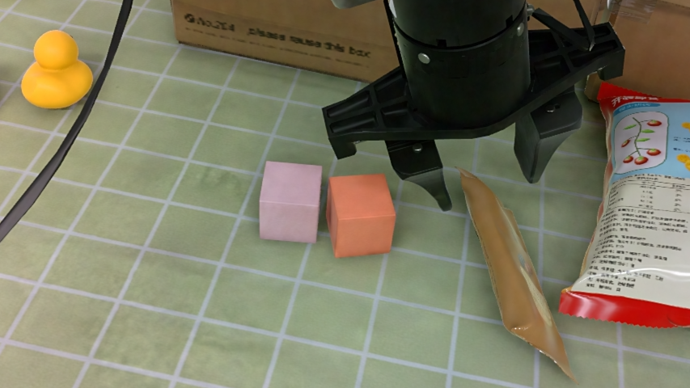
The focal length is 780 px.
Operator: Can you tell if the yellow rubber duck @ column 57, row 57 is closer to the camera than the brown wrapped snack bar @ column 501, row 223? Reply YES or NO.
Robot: NO.
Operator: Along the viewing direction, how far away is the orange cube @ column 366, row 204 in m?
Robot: 0.458
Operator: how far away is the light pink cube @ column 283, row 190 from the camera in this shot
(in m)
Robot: 0.463
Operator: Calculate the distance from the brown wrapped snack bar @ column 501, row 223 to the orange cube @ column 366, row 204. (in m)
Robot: 0.079
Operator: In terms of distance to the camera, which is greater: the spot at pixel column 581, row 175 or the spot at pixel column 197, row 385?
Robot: spot at pixel column 581, row 175
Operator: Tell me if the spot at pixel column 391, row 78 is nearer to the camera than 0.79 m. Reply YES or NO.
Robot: YES.
